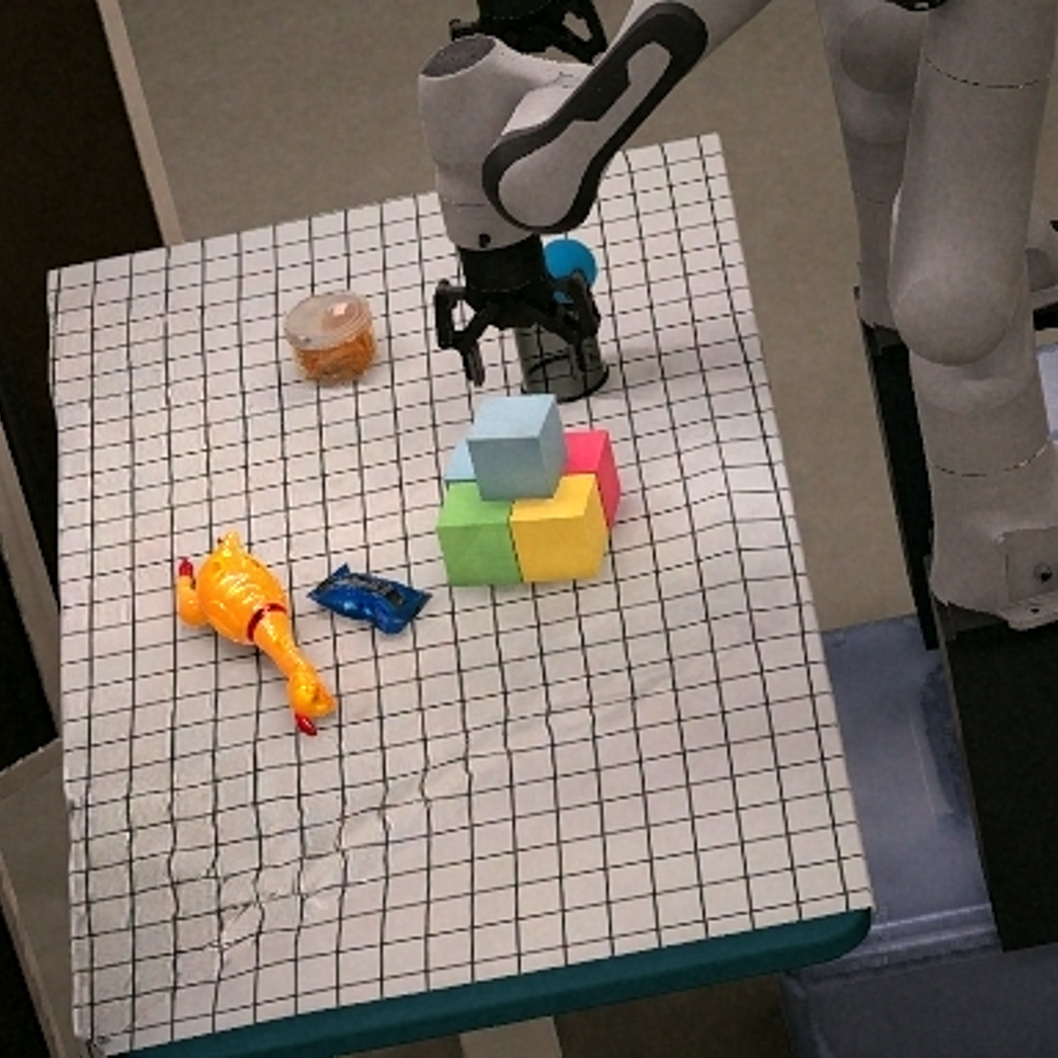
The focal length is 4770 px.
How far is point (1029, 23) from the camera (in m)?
3.903
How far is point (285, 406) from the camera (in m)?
4.798
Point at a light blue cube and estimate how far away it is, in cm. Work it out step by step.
Position in the image: (519, 469)
Opposite edges: (515, 397), (520, 498)
Size in pixels = sqrt((520 - 515)**2 + (498 - 397)**2) = 101 px
True size ~ 9.5 cm
Distance = focal length * true size / size in pixels = 4770 * 9.5 / 101 = 448.7 cm
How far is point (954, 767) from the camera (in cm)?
463.4
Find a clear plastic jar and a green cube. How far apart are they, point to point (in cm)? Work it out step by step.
Clear plastic jar: at (337, 362), depth ~ 478.9 cm
Green cube: at (467, 530), depth ~ 441.1 cm
Difference across the image ~ 20.8 cm
Depth difference = 478.9 - 441.1 = 37.8 cm
Distance = sqrt(difference across the image**2 + depth difference**2) = sqrt(20.8**2 + 37.8**2) = 43.1 cm
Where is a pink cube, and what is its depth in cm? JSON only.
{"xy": [596, 444], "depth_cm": 447.1}
